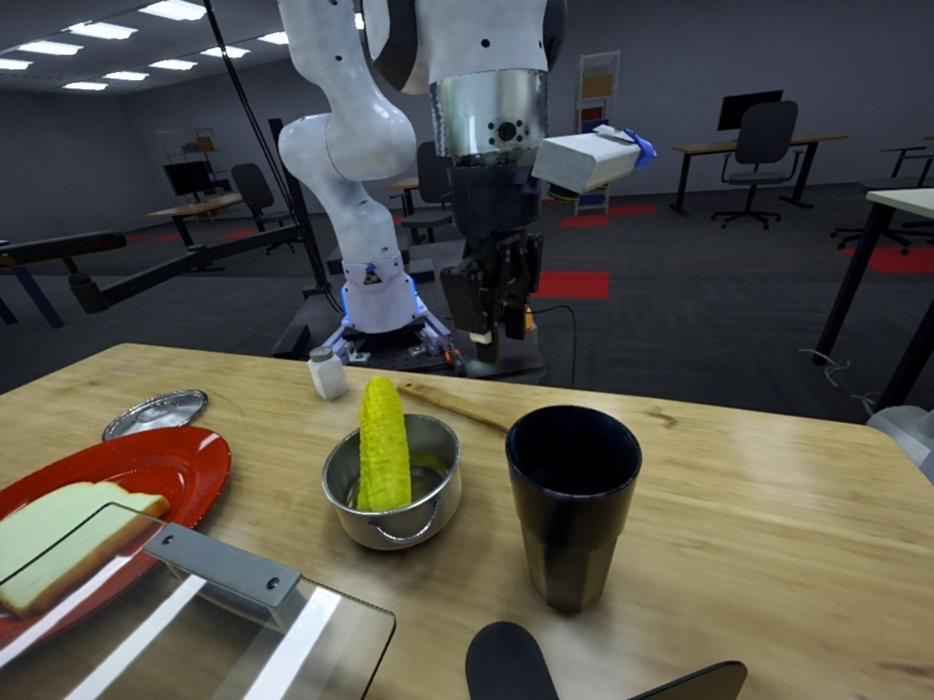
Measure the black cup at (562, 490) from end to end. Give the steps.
Real span ≈ 13.5 cm
Edges: (536, 589), (585, 407)
Span in pixels = √((585 − 536)² + (589 − 407)²) = 188 px
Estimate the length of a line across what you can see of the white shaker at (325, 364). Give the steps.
Real span ≈ 7.2 cm
Edges: (319, 347), (336, 396)
Span in pixels = √((336 − 319)² + (396 − 347)²) = 52 px
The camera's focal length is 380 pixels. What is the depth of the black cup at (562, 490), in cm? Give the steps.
Distance from the camera = focal length × real span ÷ span in pixels = 380 × 13.5 ÷ 188 = 27.3 cm
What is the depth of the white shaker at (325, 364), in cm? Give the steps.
Distance from the camera = focal length × real span ÷ span in pixels = 380 × 7.2 ÷ 52 = 52.6 cm
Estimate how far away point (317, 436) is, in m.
0.460
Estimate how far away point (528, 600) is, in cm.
27.3
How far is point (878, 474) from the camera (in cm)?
34.2
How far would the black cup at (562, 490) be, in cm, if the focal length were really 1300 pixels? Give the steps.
Distance from the camera = focal length × real span ÷ span in pixels = 1300 × 13.5 ÷ 188 = 93.4 cm
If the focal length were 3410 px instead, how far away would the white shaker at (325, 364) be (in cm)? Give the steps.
Distance from the camera = focal length × real span ÷ span in pixels = 3410 × 7.2 ÷ 52 = 472.2 cm
